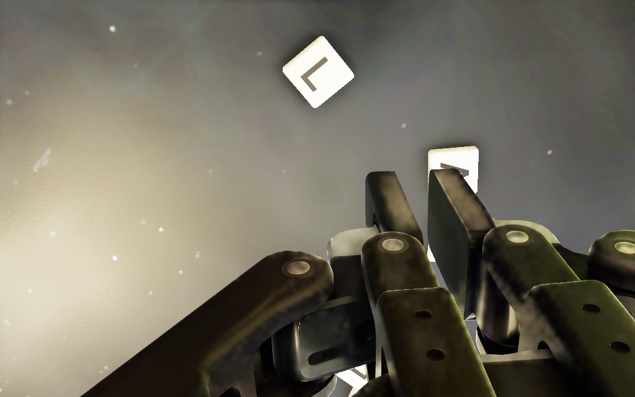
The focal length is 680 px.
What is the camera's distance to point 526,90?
0.253 m

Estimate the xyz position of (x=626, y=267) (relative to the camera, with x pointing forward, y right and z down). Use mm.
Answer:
(119, 54, 12)

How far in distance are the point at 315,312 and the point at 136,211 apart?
15.7 cm

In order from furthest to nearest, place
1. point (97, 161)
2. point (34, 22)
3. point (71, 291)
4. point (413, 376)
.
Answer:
point (71, 291) → point (97, 161) → point (34, 22) → point (413, 376)

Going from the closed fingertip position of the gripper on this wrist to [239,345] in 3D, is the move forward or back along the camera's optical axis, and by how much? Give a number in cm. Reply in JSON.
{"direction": "back", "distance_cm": 7.0}

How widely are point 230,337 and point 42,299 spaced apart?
195mm

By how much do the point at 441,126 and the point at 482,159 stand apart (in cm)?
2.2

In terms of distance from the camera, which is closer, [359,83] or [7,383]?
[359,83]

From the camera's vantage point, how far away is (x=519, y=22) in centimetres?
24.2

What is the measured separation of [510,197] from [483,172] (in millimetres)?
16

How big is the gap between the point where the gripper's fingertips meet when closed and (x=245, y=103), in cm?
9.5

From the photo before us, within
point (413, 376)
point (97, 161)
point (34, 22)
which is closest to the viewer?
point (413, 376)

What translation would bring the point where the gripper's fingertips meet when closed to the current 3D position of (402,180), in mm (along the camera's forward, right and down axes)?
(90, 9, -8)

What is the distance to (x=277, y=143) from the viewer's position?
0.253 m

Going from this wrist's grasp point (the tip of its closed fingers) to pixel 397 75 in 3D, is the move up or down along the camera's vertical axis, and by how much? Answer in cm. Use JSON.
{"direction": "up", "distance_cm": 4.6}

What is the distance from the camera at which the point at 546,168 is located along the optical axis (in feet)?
0.873

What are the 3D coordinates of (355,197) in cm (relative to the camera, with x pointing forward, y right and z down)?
(26.4, 1.5, 0.0)

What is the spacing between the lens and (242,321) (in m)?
0.106

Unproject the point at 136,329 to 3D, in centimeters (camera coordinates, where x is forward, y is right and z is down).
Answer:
(28.1, -7.5, 5.4)

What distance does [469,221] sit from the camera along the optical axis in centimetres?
14.0

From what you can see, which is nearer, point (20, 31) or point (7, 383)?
point (20, 31)

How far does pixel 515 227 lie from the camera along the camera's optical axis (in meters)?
0.131

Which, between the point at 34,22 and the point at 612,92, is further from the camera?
the point at 612,92

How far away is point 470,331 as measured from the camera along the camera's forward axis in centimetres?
29.5

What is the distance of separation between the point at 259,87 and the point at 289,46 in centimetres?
1.8

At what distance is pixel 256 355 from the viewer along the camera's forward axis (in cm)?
12.2
